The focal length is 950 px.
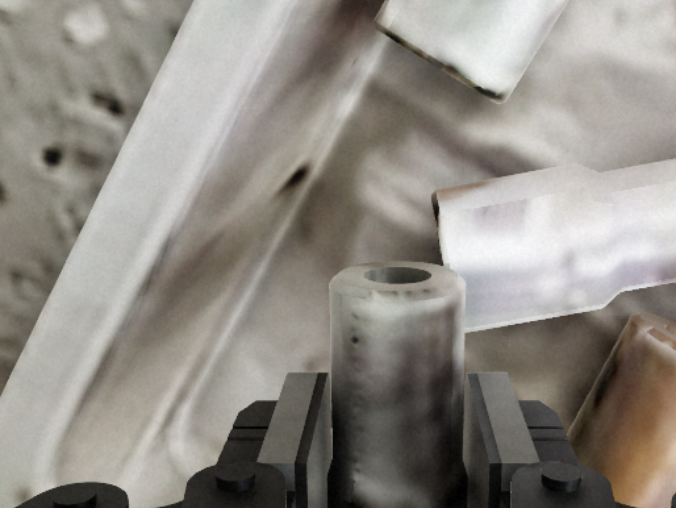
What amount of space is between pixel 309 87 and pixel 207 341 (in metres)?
0.056

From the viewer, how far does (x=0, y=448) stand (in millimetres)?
166

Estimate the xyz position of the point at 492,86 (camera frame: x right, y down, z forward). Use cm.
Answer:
(2.5, -2.7, 15.3)

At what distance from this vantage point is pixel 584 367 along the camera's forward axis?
0.616 ft

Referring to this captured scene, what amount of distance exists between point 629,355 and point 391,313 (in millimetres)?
57

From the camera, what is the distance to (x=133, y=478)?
0.186 metres

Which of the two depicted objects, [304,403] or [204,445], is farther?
[204,445]

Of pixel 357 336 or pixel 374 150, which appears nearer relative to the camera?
pixel 357 336

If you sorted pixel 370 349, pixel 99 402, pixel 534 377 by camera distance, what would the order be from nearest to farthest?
pixel 370 349, pixel 99 402, pixel 534 377

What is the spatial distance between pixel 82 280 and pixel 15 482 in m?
0.040

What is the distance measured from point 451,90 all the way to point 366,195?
0.026m

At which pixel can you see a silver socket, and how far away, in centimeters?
[372,466], 14.2 centimeters

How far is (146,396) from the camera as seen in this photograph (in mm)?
180

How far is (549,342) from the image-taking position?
18.7cm

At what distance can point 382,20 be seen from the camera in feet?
0.510

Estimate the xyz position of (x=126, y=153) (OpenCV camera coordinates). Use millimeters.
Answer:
(-34, -16, 154)

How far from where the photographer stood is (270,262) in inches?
7.31

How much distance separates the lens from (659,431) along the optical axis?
0.163 metres

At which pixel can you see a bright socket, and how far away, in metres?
(570,263), 0.155 metres
